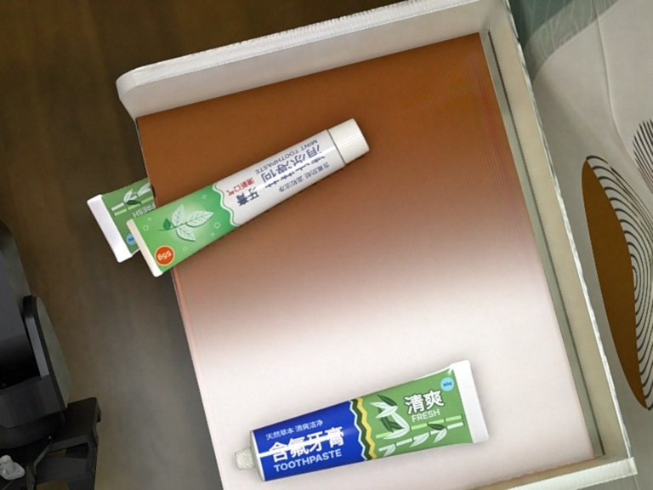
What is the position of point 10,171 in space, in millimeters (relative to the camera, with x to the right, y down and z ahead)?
(-290, -68, 1295)

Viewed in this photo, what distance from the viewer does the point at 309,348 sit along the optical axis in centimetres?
95.2

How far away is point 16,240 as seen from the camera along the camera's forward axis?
4.223ft

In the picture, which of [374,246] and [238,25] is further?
[238,25]

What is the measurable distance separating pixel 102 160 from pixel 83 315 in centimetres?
14.3

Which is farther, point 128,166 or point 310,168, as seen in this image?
point 128,166

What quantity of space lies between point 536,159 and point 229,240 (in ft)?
0.703

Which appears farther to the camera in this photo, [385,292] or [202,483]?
[202,483]

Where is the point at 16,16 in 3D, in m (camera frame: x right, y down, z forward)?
(-0.289, -0.213, 1.313)

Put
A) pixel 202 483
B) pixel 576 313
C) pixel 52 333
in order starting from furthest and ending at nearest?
pixel 202 483, pixel 52 333, pixel 576 313

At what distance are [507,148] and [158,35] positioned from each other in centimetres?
46.0

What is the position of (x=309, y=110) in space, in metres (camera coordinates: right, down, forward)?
(-0.011, -0.093, 0.972)

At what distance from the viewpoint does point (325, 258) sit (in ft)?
3.147

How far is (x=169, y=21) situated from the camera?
131.0 cm

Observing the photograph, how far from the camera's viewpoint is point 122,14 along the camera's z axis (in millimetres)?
1312

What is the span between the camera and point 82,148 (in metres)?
1.297

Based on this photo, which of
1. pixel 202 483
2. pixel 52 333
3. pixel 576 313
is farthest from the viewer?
pixel 202 483

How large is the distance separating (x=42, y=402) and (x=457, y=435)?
294mm

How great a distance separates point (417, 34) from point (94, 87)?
45.4 cm

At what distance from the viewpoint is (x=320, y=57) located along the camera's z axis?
0.939m

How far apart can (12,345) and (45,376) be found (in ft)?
0.105

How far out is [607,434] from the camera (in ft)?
3.003

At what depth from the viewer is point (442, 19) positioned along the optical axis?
0.923m
